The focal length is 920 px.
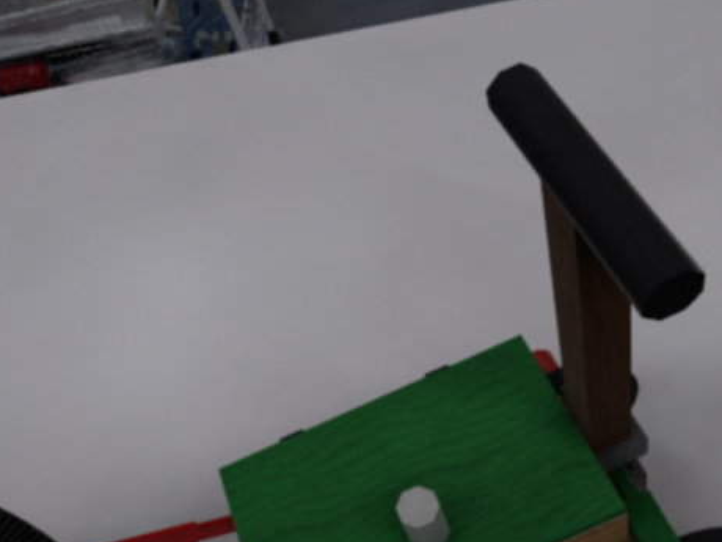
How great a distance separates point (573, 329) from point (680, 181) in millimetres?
321

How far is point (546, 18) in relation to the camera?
0.732 metres

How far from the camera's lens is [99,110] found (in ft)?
2.610

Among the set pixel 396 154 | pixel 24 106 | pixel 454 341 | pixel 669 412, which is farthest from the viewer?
pixel 24 106

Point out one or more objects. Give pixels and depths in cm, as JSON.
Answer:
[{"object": "handle", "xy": [605, 242], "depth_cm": 25.3}, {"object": "wire cart", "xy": [237, 30], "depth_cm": 177.3}, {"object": "lid", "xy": [379, 516], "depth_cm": 38.1}]

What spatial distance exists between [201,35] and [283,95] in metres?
1.263

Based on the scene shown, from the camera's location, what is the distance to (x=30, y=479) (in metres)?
0.580

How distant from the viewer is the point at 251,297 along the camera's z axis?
2.064 feet

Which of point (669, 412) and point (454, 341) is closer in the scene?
point (669, 412)

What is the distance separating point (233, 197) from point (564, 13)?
296mm

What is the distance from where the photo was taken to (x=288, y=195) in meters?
0.680

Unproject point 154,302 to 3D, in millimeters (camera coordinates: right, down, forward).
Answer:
(-145, 22, 647)

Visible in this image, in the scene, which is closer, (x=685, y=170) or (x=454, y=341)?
(x=454, y=341)

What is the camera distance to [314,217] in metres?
0.661

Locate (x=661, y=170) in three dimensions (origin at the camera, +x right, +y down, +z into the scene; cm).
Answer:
(19.8, -6.6, 61.4)

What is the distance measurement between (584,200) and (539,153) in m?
0.025

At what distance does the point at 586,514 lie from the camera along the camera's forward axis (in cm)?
36.2

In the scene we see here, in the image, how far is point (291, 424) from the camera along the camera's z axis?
0.561 metres
